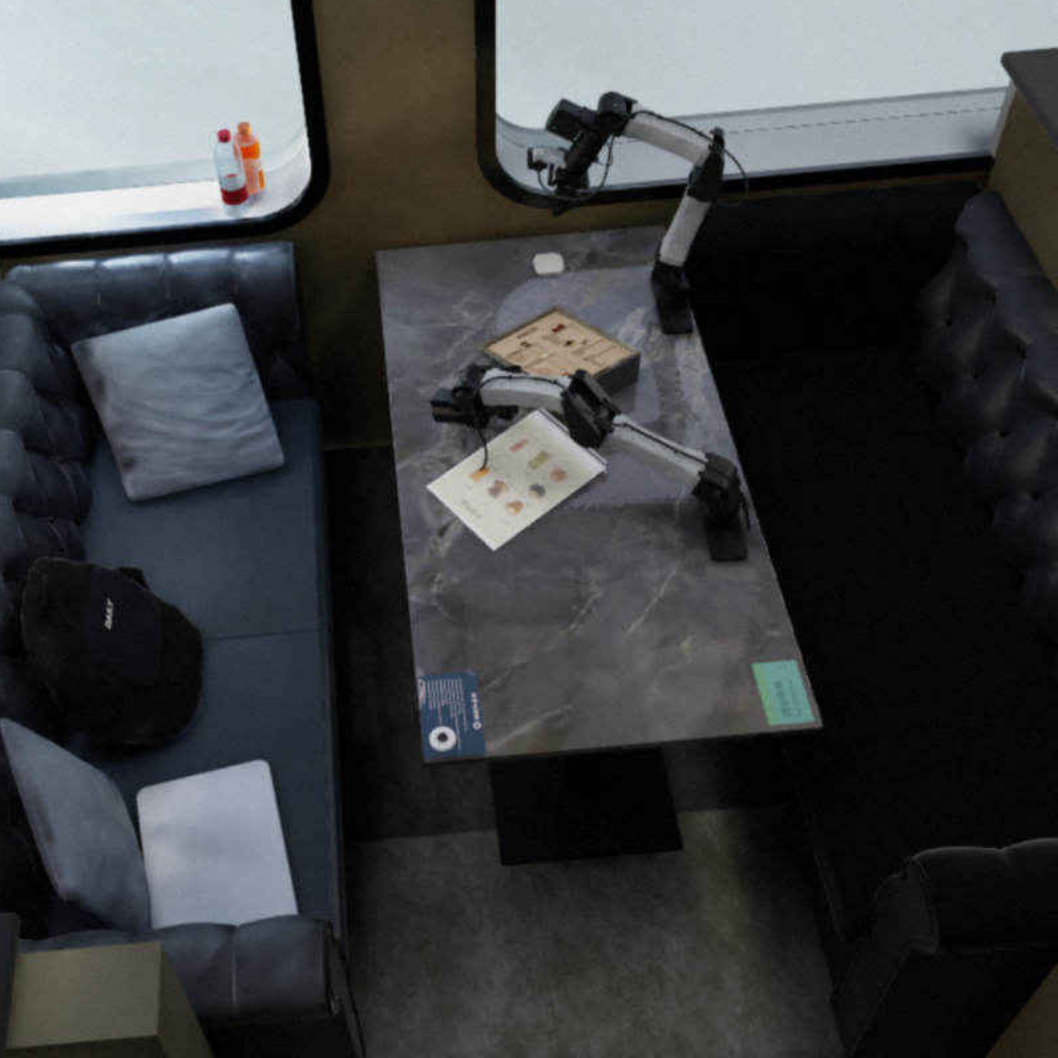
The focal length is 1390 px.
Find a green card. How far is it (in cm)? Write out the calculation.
Pixel: (783, 703)
Opposite edges: (774, 661), (792, 724)
Size in the image = √((792 - 774)² + (724 - 661)²) = 66 px
Real size ≈ 12.3 cm
Distance from the camera = focal length · real size / size in the image = 1390 · 12.3 / 66 = 259.0 cm
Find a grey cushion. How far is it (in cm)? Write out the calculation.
Pixel: (154, 412)
Opposite edges: (156, 321), (198, 486)
Size in the image = √((198 - 156)² + (486 - 321)²) = 170 px
Real size ≈ 39.4 cm
Distance from the camera = focal length · real size / size in the image = 1390 · 39.4 / 170 = 322.2 cm
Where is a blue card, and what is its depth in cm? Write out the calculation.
Pixel: (448, 709)
Opposite edges: (421, 717), (481, 712)
Size in the image = √((481 - 421)² + (717 - 712)²) = 60 px
Real size ≈ 10.7 cm
Distance from the camera = focal length · real size / size in the image = 1390 · 10.7 / 60 = 247.9 cm
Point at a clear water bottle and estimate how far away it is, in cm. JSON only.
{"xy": [227, 172], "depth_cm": 317.7}
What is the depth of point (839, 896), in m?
2.56
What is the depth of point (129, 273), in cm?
324.2
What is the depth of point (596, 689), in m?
2.50
